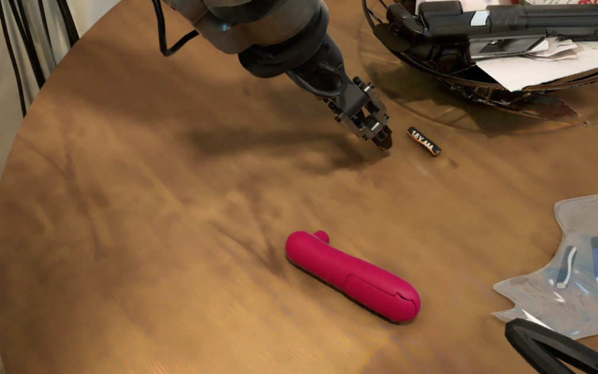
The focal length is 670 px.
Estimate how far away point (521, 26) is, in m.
0.637
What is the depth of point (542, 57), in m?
0.650
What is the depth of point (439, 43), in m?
0.648
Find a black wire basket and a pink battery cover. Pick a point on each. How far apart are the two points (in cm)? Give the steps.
Black wire basket: at (542, 87), depth ≈ 60.8 cm
Pink battery cover: at (401, 305), depth ≈ 54.0 cm
Offset across the image ≈ 23.1 cm
Depth offset = 60.8 - 54.0 = 6.8 cm
Straight-line distance = √(offset across the image² + depth offset²) = √(23.1² + 6.8²) = 24.1 cm
